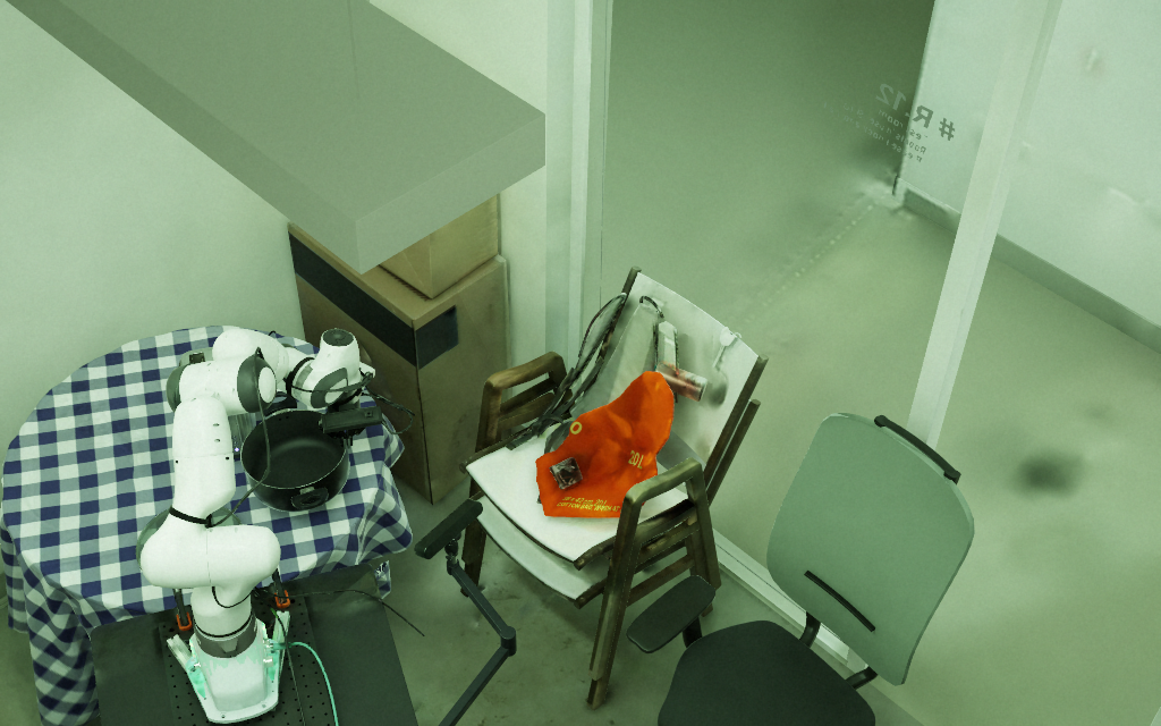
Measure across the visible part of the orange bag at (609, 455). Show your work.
Actual span: about 43.0 cm
Edge pixels: (551, 516), (672, 391)
Span in pixels = sqrt((672 - 551)^2 + (516 - 391)^2) = 174 px
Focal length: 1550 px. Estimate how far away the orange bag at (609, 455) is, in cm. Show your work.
Distance from the camera = focal length * actual span / span in pixels = 1550 * 43.0 / 174 = 383.0 cm
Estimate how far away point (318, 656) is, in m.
3.139
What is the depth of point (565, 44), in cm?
369.4
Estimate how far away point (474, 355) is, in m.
4.367
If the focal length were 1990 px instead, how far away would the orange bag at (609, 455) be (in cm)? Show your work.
Distance from the camera = focal length * actual span / span in pixels = 1990 * 43.0 / 174 = 491.8 cm
